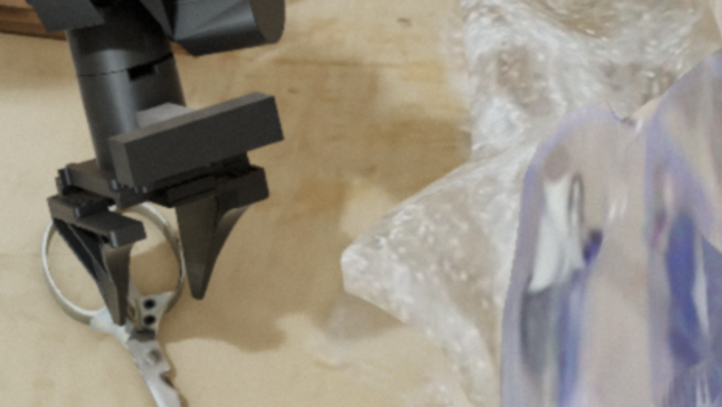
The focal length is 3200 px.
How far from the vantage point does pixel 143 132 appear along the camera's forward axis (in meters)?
1.720

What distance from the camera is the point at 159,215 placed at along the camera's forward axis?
6.364ft

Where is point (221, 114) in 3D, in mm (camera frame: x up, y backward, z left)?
(48, -1727, 75)

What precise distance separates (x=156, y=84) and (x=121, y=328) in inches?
6.92

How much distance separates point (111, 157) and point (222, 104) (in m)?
0.085

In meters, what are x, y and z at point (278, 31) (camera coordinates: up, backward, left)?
(0.095, -1.778, 0.046)

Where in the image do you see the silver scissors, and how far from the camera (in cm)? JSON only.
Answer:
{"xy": [131, 337], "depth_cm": 188.7}

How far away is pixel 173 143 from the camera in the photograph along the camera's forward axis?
5.633 ft

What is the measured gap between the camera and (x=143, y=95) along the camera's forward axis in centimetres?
178.1

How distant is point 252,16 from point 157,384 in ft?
0.818

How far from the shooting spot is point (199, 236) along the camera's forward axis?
185.6cm

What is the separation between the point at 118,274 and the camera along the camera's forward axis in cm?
182.1

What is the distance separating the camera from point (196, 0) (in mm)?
1751

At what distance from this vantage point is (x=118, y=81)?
177.8 centimetres
